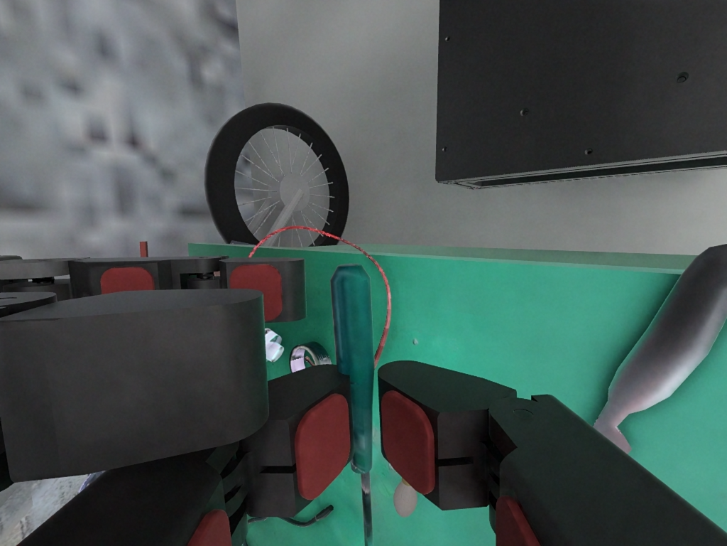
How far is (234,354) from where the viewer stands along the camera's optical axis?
3.42 inches

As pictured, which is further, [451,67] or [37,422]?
[451,67]

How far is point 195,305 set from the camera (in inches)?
3.29

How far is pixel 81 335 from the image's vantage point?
0.244 ft

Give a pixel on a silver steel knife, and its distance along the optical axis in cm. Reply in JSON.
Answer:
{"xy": [679, 325], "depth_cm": 16.1}

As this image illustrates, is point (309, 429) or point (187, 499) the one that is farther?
point (309, 429)

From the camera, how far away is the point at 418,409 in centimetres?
12.1

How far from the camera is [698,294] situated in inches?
6.14

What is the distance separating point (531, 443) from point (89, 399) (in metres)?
0.114

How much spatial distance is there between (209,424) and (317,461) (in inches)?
2.17

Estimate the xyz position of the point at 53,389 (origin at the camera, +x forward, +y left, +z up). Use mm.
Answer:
(74, 69, -26)

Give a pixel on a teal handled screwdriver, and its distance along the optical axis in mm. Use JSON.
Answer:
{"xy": [352, 322], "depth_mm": 144}

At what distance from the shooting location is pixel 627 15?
0.451 metres

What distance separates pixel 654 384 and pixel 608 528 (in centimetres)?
14.3

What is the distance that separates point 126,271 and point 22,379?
0.135 metres

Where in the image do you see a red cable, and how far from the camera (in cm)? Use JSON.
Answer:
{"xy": [386, 329], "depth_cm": 27.2}

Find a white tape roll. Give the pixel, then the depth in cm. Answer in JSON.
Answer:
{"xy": [319, 351], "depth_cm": 35.4}

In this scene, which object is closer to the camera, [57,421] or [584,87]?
[57,421]

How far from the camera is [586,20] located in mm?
481

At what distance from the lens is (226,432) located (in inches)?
3.46

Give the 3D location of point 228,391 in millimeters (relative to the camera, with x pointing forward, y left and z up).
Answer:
(87, 35, -31)
